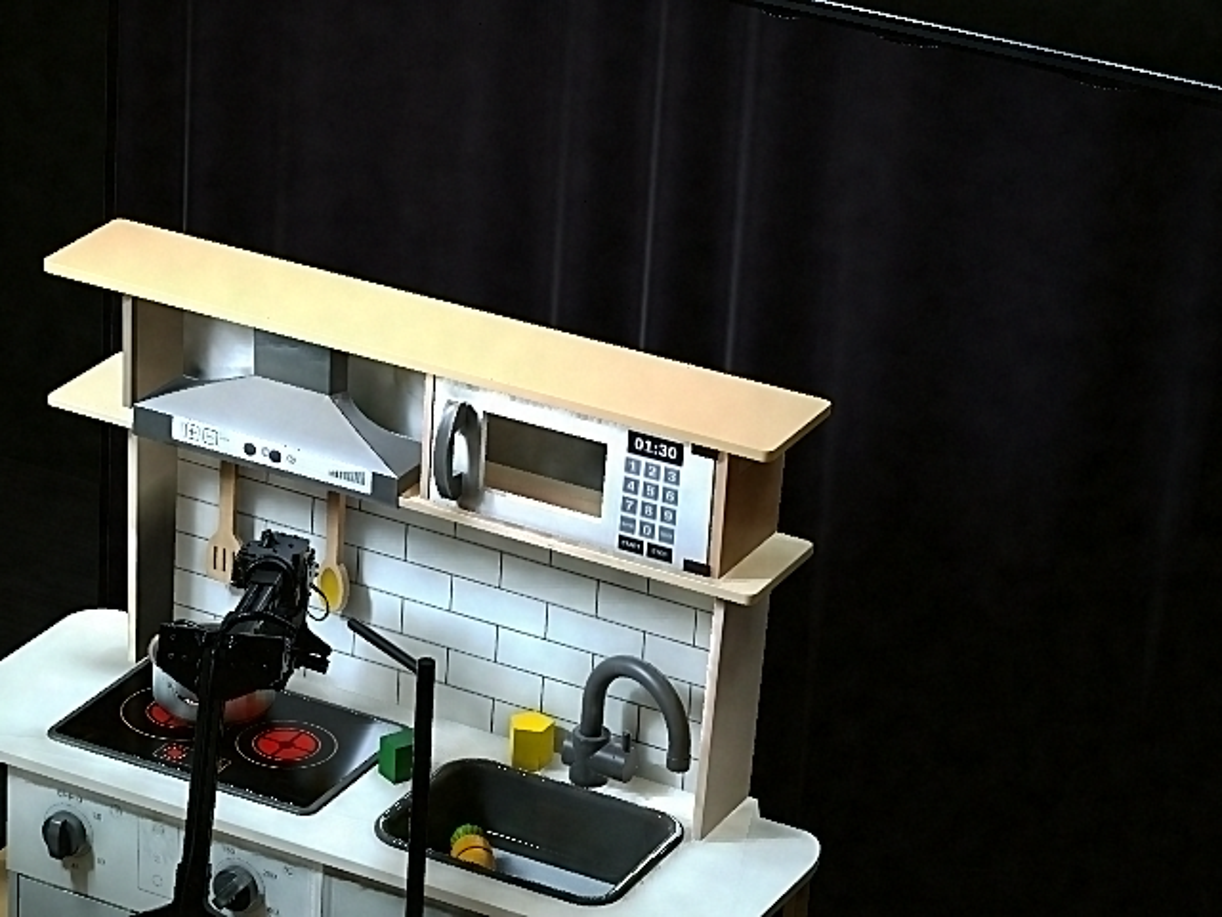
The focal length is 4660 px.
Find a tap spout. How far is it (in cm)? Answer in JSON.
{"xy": [589, 719], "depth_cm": 415.2}
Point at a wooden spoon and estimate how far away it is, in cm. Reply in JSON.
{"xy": [338, 585], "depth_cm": 424.9}
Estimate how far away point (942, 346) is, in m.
4.785
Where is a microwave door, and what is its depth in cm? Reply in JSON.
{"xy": [594, 497], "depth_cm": 400.9}
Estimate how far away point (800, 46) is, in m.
4.718
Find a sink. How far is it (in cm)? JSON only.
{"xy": [611, 851], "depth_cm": 415.2}
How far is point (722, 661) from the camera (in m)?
4.033
